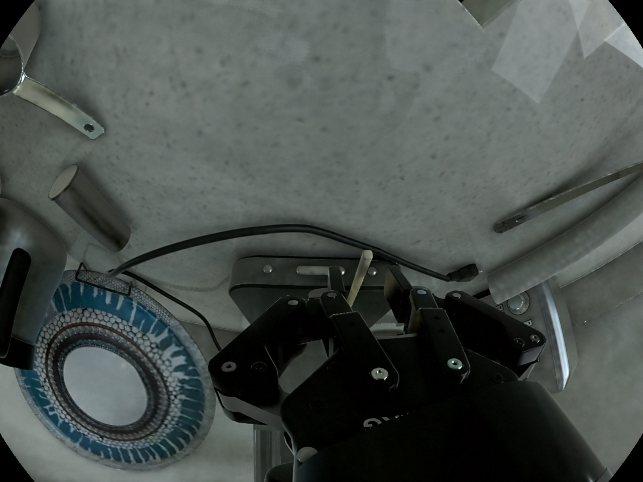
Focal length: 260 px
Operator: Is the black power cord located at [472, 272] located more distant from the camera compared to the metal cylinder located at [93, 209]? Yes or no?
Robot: Yes
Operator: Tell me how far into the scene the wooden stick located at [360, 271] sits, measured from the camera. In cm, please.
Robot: In this image, the depth of the wooden stick located at [360, 271] is roughly 17.7 cm.
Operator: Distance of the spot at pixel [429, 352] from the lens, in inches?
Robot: In camera coordinates, the spot at pixel [429, 352] has a depth of 3.1 in.
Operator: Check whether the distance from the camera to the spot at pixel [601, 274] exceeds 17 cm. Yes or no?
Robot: Yes
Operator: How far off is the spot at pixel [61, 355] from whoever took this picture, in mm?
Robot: Seen from the camera, the spot at pixel [61, 355] lies at a depth of 248 mm.
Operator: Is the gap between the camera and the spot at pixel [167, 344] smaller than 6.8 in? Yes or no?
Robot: No
